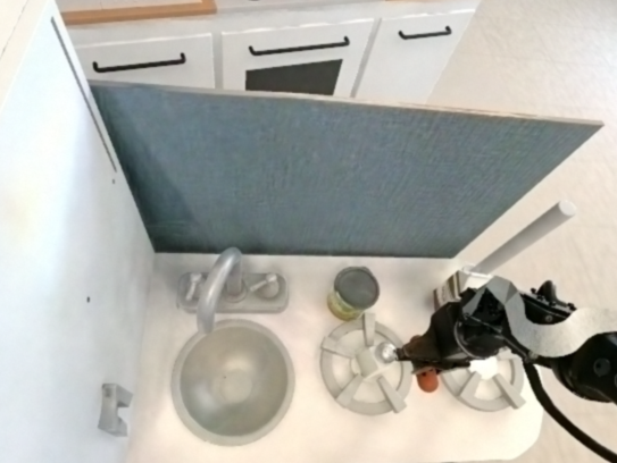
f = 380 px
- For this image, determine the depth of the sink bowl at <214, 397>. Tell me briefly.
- Depth: 52.8 centimeters.
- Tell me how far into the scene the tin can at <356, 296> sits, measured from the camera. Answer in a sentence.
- It's roughly 52.7 centimeters from the lens.
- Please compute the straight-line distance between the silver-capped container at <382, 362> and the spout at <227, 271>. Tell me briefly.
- Best guess: 22.1 centimeters.
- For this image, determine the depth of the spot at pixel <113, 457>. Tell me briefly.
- About 38.1 centimeters.
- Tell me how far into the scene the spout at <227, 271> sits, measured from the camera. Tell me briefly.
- Approximately 40.1 centimeters.
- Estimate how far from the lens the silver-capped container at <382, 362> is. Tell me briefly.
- 46.5 centimeters.
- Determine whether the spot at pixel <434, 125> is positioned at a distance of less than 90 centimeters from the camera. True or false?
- True
